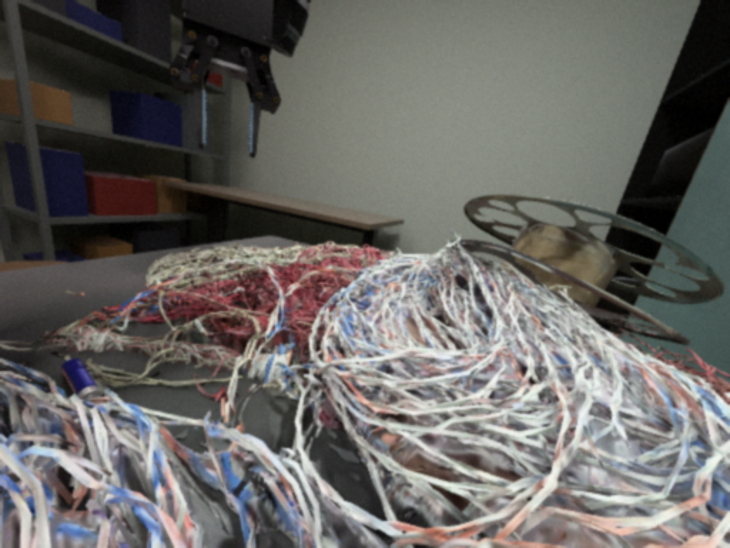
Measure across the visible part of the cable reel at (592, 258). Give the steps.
Actual size: about 28.5 cm
Edge pixels: (472, 198), (682, 303)
Apparent size = sqrt((682 - 472)^2 + (303 - 198)^2) = 235 px
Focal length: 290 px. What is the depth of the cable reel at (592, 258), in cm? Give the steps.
Distance = focal length * actual size / apparent size = 290 * 28.5 / 235 = 35.2 cm
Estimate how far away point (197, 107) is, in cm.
33.3
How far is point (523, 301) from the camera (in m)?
0.279
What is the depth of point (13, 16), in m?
1.077
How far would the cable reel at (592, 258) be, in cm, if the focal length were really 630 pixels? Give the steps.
Distance = focal length * actual size / apparent size = 630 * 28.5 / 235 = 76.4 cm
